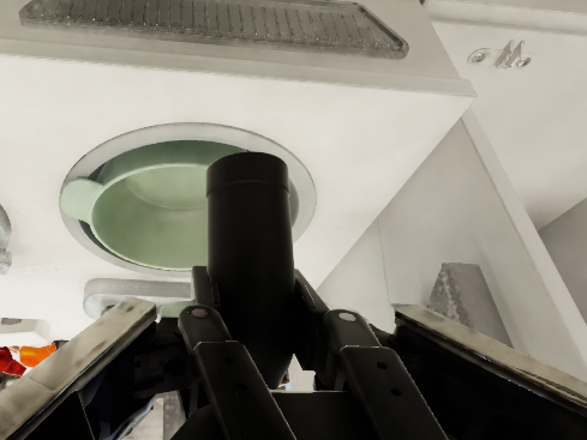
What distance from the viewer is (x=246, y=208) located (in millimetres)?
152

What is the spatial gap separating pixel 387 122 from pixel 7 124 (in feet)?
0.630

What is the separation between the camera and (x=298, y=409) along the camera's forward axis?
0.093 metres

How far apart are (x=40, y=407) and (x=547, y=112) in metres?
0.402

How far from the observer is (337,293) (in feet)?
1.169

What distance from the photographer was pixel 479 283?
22.2 centimetres

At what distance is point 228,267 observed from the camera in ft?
0.479

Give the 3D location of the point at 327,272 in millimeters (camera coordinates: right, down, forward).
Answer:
(20, 44, 370)

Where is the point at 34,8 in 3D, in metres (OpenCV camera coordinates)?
(-0.126, -0.104, 0.191)

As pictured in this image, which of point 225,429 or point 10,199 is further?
point 10,199

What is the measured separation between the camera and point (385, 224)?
0.304m

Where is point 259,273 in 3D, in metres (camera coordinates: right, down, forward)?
(-0.013, 0.018, 0.145)

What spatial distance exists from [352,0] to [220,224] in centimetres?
18.6

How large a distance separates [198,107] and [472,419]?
16.3cm

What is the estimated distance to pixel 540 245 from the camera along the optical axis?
0.692 ft

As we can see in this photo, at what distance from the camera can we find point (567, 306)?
0.195 m

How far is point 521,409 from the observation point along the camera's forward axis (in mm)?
112

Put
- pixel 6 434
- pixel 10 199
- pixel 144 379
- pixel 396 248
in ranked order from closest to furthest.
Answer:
pixel 6 434, pixel 144 379, pixel 10 199, pixel 396 248

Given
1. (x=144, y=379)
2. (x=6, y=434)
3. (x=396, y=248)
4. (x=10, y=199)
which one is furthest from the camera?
(x=396, y=248)

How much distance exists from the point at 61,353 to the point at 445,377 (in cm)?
9.7

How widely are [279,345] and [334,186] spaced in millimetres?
152

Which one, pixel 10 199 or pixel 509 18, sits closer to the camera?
pixel 10 199

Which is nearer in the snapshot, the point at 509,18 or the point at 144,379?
the point at 144,379
